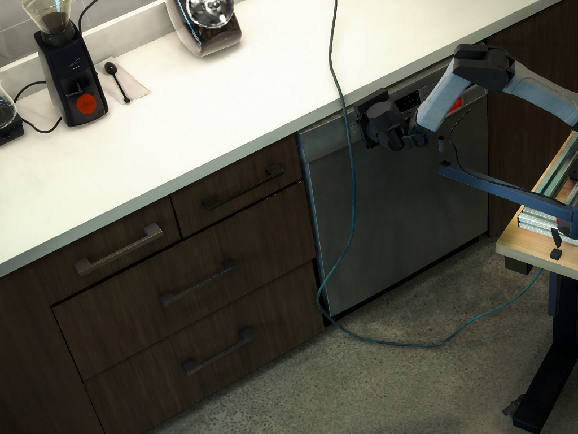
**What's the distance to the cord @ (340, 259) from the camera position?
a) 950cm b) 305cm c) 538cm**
b

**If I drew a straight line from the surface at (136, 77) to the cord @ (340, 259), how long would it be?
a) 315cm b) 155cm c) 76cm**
c

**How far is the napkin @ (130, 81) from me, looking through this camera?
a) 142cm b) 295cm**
b

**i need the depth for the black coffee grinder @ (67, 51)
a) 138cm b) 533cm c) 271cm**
c

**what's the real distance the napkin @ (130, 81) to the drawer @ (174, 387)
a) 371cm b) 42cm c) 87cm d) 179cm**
c

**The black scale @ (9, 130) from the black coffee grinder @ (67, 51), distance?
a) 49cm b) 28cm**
b

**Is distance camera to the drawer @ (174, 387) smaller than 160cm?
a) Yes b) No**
b

